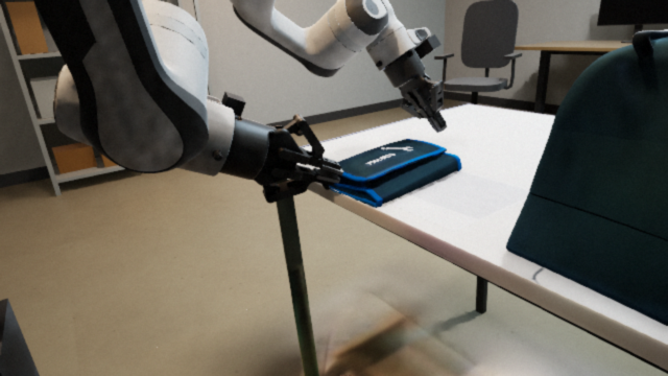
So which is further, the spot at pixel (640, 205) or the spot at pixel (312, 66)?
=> the spot at pixel (312, 66)
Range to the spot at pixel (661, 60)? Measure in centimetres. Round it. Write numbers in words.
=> thirty-seven centimetres
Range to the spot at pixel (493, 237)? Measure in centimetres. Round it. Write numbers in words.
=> fifty-eight centimetres
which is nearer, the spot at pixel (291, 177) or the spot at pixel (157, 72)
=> the spot at pixel (157, 72)
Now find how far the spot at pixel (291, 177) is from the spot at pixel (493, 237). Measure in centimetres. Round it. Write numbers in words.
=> twenty-nine centimetres
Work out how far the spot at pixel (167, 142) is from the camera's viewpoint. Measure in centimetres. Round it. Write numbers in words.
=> thirty-five centimetres
